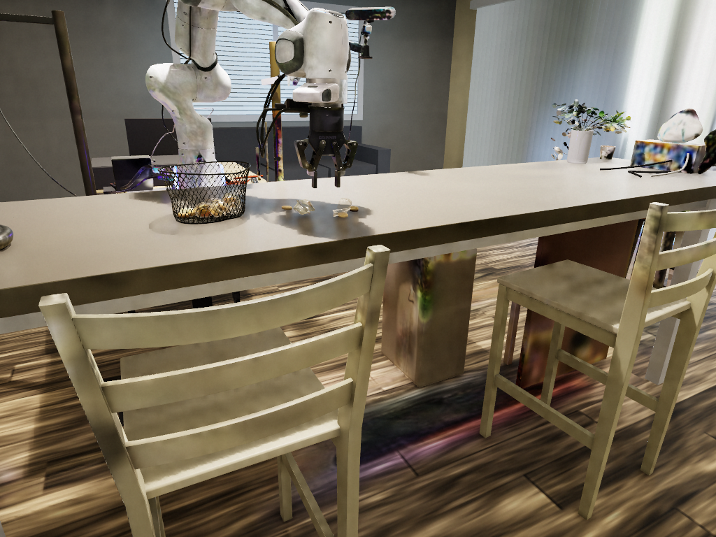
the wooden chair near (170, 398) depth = 61 centimetres.
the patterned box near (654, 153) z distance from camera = 180 centimetres.
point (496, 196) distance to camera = 127 centimetres.
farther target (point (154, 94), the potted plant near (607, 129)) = The potted plant near (607, 129).
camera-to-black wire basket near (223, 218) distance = 99 centimetres.
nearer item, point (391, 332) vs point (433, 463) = Point (433, 463).
